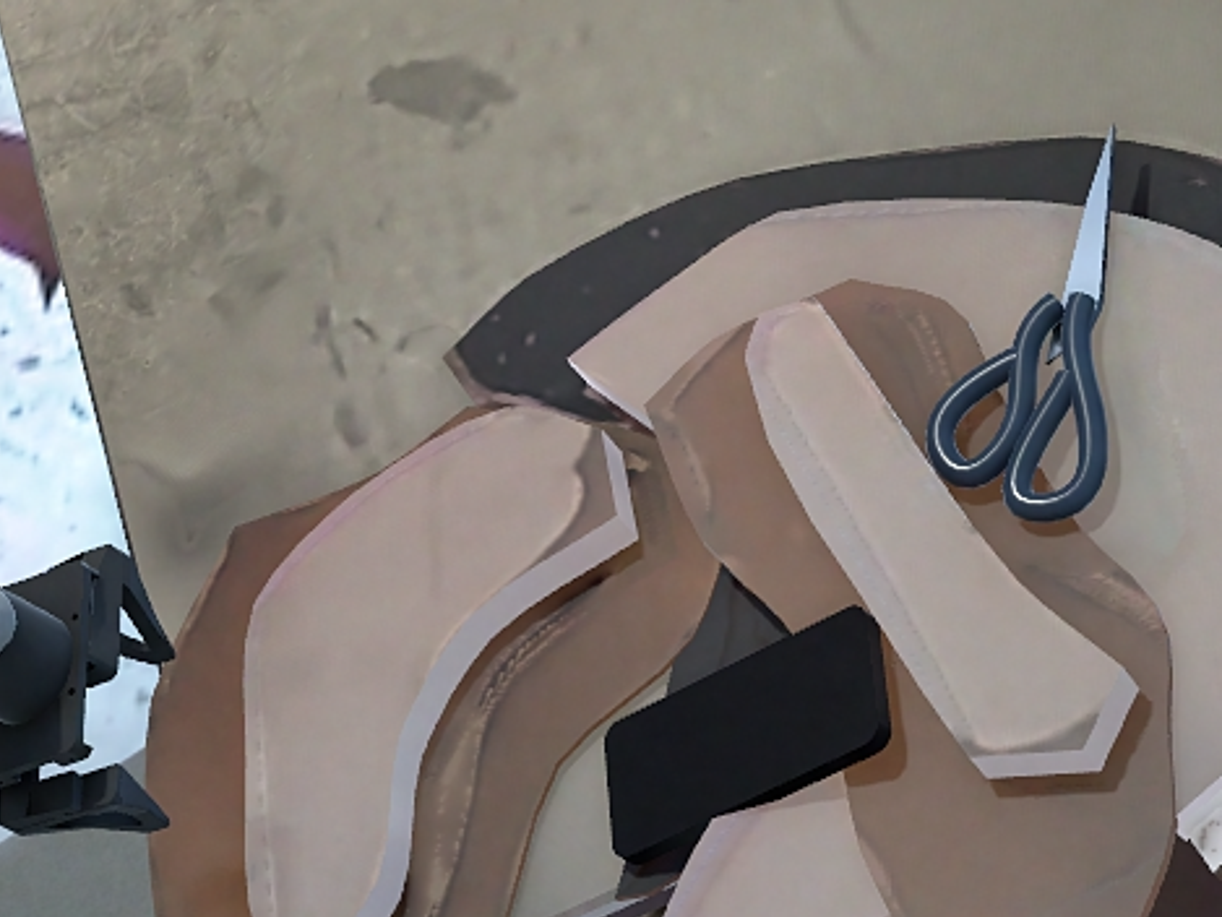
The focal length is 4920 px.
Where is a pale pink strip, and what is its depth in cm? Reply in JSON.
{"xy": [842, 475], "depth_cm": 242.8}
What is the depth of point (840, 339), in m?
2.460
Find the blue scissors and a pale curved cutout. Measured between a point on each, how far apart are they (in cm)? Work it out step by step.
Blue scissors: pixel (1025, 433), depth ≈ 240.4 cm
Pale curved cutout: pixel (329, 881), depth ≈ 249.4 cm
Offset across the image ≈ 40.8 cm
Depth offset = 249.4 - 240.4 = 9.0 cm
Straight-line distance = √(offset across the image² + depth offset²) = √(40.8² + 9.0²) = 41.8 cm
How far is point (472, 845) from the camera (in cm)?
249.7
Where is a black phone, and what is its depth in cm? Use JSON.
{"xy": [663, 748], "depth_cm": 245.3}
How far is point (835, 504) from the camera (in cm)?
242.4
